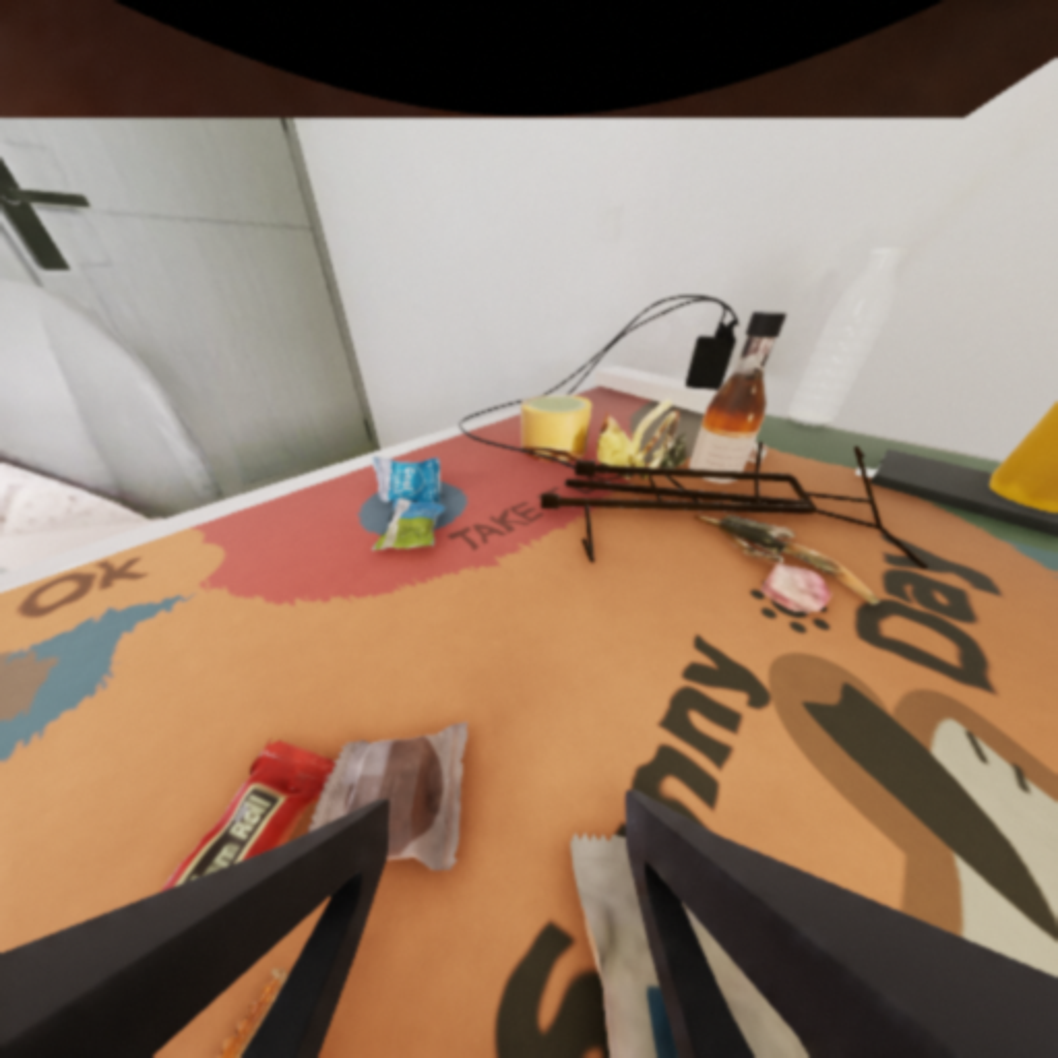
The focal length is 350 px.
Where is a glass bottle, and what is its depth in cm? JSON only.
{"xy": [747, 403], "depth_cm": 29.8}
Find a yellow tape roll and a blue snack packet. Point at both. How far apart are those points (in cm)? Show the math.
Yellow tape roll: at (558, 414), depth ≈ 34.6 cm
Blue snack packet: at (424, 474), depth ≈ 30.7 cm
Gap across the image ≈ 13.8 cm
Depth gap = 34.6 − 30.7 = 3.9 cm
Straight-line distance = √(gap across the image² + depth gap²) = √(13.8² + 3.9²) = 14.3 cm
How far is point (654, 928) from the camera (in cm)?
6.9
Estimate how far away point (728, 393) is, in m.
0.305
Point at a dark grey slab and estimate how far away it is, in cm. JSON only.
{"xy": [941, 484], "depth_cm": 31.7}
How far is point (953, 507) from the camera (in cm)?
30.3
